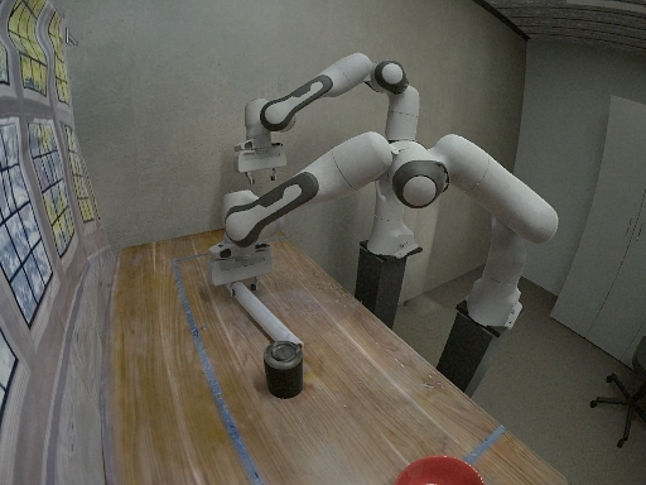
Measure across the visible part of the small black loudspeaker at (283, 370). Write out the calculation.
Actual size: about 7.5 cm
Edges: (264, 370), (304, 370)
Size in the image = 304 - 264 = 40 px
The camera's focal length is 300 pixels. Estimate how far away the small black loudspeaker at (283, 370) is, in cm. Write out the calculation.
Distance = focal length * actual size / size in the image = 300 * 7.5 / 40 = 56.2 cm
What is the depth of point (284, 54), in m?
1.139
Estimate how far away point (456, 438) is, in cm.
45.4
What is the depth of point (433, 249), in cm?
225.3
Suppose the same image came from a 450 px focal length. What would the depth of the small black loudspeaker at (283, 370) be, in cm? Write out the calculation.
Distance = focal length * actual size / size in the image = 450 * 7.5 / 40 = 84.4 cm
